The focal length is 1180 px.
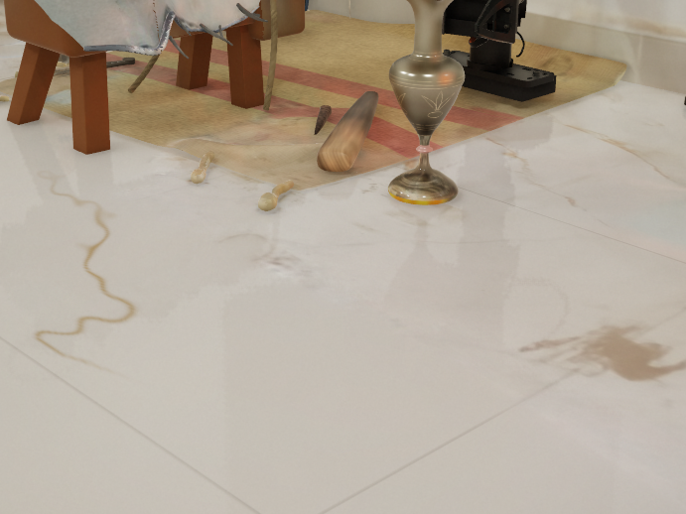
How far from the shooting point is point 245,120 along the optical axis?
1.664 metres

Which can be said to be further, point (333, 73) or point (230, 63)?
point (333, 73)

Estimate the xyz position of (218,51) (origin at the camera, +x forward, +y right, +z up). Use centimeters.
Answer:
(204.0, -21.6, 35.9)

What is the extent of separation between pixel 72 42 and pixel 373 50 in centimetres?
70.0

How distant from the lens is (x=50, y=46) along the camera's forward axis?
1.516 meters

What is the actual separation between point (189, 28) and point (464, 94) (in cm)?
47.3

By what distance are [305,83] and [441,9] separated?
0.569 m

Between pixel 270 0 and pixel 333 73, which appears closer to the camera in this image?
pixel 270 0

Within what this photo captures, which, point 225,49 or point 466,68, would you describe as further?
point 225,49

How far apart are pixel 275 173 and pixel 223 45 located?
68.9cm

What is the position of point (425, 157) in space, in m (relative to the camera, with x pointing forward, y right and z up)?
(1.383, 0.097, 0.118)

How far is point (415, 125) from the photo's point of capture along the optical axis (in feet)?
4.458

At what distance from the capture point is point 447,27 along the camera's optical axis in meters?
1.469

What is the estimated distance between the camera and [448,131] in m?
1.623

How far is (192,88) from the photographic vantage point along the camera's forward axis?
1.812m

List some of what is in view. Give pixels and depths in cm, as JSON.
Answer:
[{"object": "brown wooden stick", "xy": [336, 153], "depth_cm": 144.5}, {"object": "shiny metal vase", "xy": [435, 76], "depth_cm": 130.8}]

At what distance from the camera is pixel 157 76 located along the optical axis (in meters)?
1.879

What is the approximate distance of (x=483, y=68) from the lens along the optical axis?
1740mm
